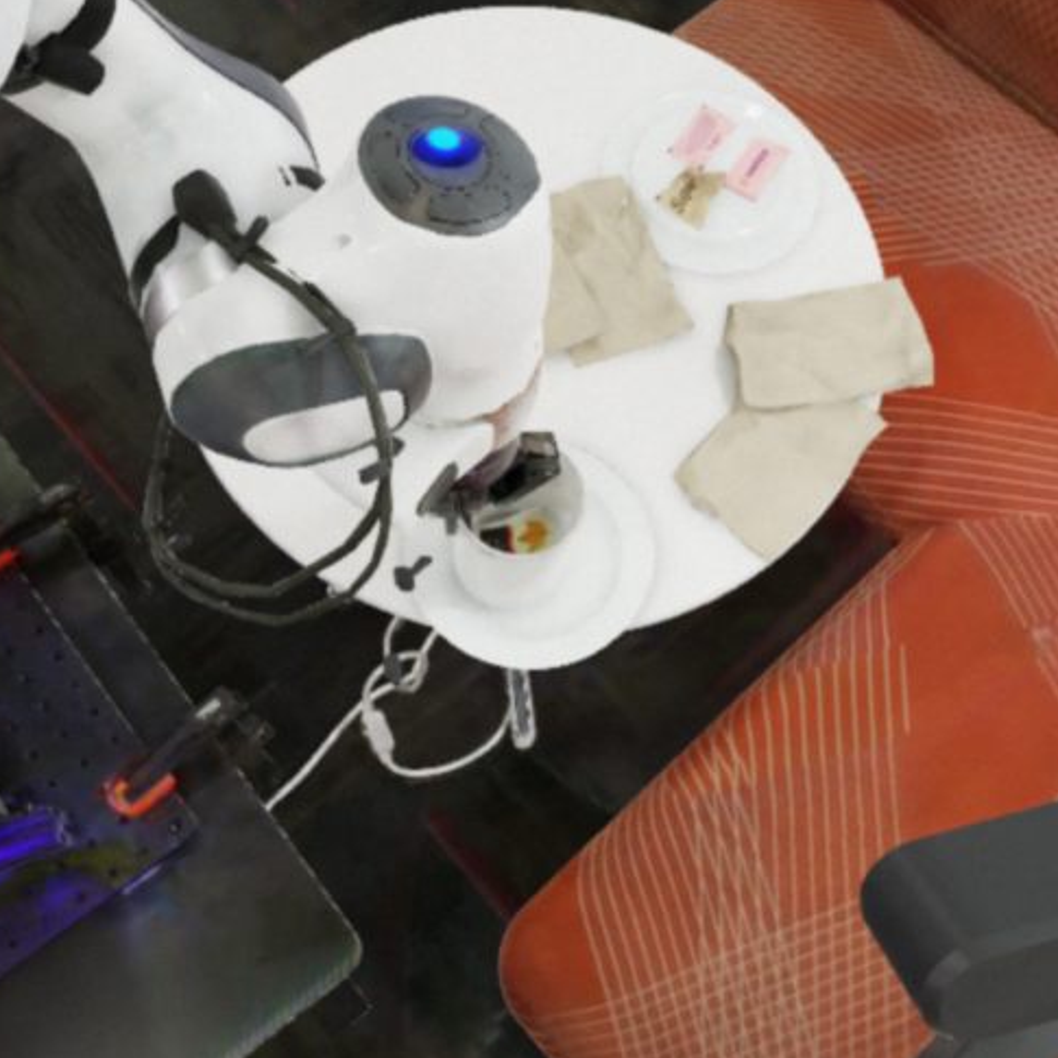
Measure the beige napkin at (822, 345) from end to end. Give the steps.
Physical size ≈ 16.7 cm
Endpoints: (733, 360), (924, 329)
Apparent size = √((924 − 733)² + (360 − 329)²) = 193 px
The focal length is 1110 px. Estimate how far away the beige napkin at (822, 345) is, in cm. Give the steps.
Depth = focal length × physical size / apparent size = 1110 × 16.7 / 193 = 96.0 cm
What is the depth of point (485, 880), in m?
1.510
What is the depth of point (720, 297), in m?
0.938
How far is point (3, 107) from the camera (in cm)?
188.4
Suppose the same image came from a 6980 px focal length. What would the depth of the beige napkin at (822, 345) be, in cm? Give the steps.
Depth = focal length × physical size / apparent size = 6980 × 16.7 / 193 = 604.0 cm
